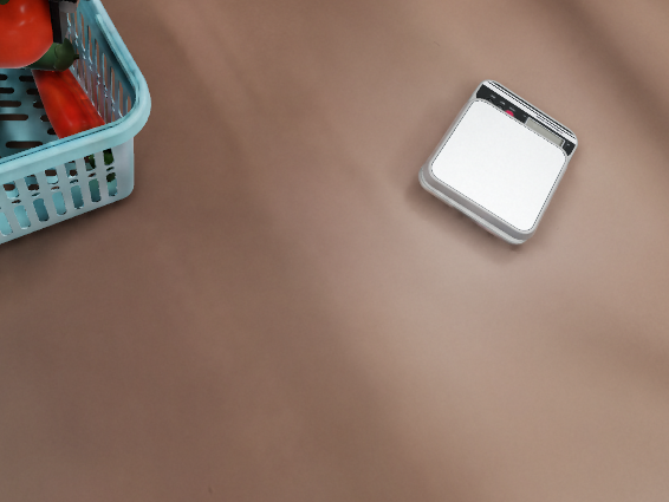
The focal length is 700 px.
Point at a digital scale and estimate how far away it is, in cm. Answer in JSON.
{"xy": [501, 180], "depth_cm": 79.9}
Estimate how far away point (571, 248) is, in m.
0.83
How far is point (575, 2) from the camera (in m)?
1.02
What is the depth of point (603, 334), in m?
0.79
